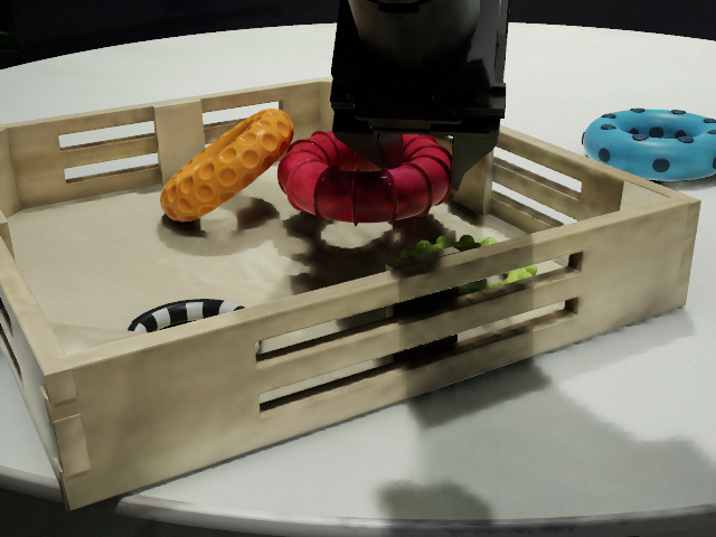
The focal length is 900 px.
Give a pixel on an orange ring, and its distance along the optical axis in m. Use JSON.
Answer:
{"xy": [217, 161], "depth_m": 0.474}

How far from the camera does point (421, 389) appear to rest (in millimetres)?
353

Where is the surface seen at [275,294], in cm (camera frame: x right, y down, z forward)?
(-4.0, 1.3, 43.3)

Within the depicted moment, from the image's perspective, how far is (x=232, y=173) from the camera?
0.47 meters

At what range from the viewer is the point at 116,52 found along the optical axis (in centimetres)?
97.8

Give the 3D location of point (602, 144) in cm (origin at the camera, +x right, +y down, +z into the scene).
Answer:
(15.8, -8.0, 58.1)

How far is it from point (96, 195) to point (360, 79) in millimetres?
228

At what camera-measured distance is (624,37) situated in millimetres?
1001

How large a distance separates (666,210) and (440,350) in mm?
118

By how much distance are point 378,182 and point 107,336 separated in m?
0.20

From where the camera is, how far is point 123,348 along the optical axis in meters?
0.28

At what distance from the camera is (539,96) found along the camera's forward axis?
2.535 ft

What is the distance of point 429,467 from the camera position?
31.5 centimetres

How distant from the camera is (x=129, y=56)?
3.135 ft

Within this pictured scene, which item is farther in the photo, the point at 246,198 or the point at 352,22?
the point at 246,198

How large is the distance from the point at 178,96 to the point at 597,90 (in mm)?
370

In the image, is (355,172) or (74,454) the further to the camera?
(355,172)

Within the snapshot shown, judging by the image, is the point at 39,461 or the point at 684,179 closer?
the point at 39,461
